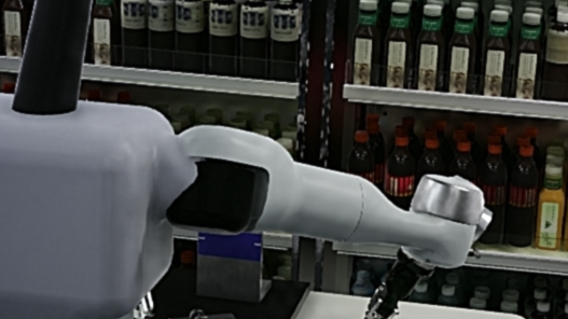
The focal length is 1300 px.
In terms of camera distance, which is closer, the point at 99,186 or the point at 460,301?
the point at 99,186

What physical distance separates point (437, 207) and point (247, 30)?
1363 mm

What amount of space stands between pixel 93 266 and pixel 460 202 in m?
0.491

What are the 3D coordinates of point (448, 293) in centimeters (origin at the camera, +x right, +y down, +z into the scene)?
(39.0, 31.8, 305.0)

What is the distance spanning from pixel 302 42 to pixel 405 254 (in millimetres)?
859

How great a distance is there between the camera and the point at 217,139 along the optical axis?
59.09 inches

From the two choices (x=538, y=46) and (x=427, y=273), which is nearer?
(x=427, y=273)

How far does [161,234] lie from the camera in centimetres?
157.0

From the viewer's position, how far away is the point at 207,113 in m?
3.263

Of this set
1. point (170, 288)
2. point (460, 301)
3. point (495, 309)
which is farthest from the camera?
point (495, 309)

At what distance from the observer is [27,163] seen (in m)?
1.464

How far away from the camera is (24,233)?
1.485 meters

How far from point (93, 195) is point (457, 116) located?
6.353 ft

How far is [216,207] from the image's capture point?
1.488 m

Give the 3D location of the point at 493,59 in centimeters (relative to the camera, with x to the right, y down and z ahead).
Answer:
(46.5, -22.2, 285.9)

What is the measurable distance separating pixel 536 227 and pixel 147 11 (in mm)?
1062

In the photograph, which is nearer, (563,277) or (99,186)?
(99,186)

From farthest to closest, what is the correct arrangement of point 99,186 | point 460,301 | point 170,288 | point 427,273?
point 460,301 > point 170,288 > point 427,273 > point 99,186

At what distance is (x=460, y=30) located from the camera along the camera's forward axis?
2.862 metres

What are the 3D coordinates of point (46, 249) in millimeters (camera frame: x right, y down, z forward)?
(-266, 101, 1485)

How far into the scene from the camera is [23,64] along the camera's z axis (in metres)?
1.536

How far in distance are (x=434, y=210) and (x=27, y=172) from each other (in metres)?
0.529

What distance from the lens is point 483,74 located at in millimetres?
2880
